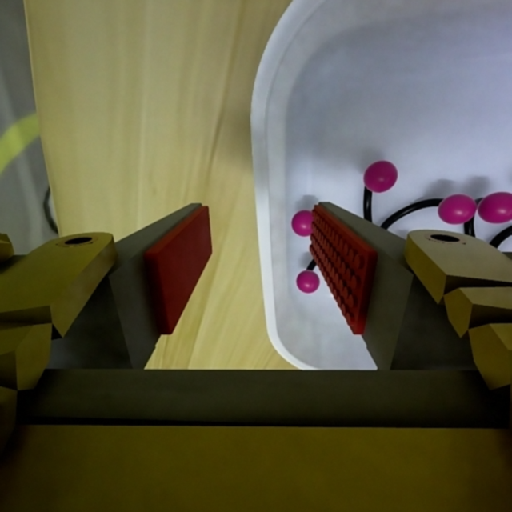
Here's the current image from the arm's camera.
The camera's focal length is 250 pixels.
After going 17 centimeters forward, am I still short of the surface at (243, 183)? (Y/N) N
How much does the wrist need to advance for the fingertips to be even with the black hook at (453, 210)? 5.1 centimeters
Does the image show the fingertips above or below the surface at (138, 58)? below
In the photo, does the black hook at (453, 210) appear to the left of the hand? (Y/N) N
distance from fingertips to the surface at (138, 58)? 17.2 centimeters
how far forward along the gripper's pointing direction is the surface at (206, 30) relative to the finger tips 10.3 centimeters
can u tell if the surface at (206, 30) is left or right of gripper left
